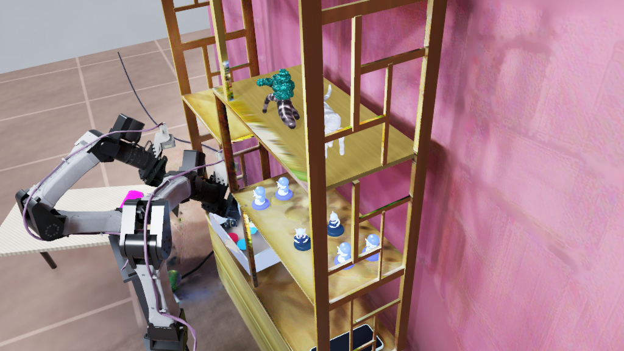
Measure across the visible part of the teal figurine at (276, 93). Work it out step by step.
Physical span: about 9.6 cm
Endpoints: (273, 75), (283, 123)
Span in pixels = sqrt((283 - 273)^2 + (123 - 75)^2) = 49 px
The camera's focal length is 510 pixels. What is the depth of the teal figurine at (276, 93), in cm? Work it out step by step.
Distance from the camera = focal length * physical span / span in pixels = 510 * 9.6 / 49 = 99.9 cm
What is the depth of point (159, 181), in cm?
151.9
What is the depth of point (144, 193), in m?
1.94
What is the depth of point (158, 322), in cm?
119.1
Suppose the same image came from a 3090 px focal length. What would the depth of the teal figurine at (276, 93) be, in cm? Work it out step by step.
Distance from the camera = focal length * physical span / span in pixels = 3090 * 9.6 / 49 = 605.4 cm
